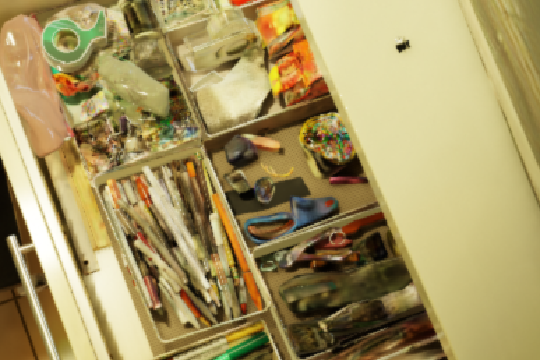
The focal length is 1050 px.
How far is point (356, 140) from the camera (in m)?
1.19
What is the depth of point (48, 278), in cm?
113.3
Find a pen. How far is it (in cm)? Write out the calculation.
Position in the image: (215, 257)
Opposite edges: (188, 163), (230, 306)
Apparent size = √((230 - 188)² + (306 - 163)²) = 149 px
Physical size ≈ 19.3 cm
Distance from the camera = focal length × physical size / apparent size = 1050 × 19.3 / 149 = 136.0 cm
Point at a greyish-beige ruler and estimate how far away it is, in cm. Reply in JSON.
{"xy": [84, 257], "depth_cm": 129.2}
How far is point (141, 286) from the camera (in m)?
1.26
